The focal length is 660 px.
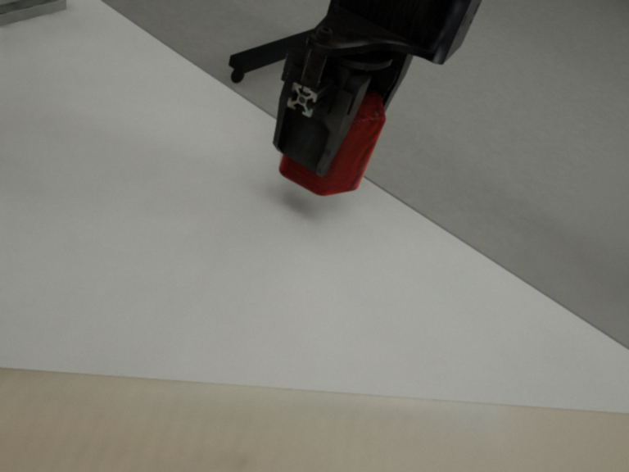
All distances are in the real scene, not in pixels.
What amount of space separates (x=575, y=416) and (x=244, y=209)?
0.206 meters

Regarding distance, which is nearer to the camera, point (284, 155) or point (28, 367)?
point (28, 367)

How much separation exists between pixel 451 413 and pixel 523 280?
0.218m

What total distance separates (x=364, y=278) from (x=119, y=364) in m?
0.116

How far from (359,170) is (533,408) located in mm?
181

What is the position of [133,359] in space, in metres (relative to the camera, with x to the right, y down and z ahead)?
(-0.066, 0.045, 0.239)

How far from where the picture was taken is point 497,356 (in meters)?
0.286

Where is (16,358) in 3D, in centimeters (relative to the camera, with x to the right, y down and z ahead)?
(-10.3, 4.2, 22.7)

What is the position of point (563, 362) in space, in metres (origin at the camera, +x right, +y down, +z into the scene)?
(0.111, 0.056, 0.293)

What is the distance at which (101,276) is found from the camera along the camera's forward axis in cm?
26.3

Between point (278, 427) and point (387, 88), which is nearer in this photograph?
point (278, 427)

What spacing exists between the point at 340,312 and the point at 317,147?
71 mm

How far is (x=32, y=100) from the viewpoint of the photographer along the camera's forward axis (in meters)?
0.333

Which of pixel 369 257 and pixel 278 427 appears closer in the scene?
pixel 278 427

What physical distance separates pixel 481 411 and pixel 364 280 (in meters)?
0.172

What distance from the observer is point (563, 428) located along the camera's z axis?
0.130 m

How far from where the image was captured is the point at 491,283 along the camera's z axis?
12.59 inches

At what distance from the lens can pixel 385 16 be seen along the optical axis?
0.246 m

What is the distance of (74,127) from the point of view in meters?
0.326

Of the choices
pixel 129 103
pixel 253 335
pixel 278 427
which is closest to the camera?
pixel 278 427

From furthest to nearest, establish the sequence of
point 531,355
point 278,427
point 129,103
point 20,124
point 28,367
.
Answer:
1. point 129,103
2. point 20,124
3. point 531,355
4. point 28,367
5. point 278,427

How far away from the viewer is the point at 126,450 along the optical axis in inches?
4.10

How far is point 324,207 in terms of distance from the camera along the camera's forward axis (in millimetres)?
330
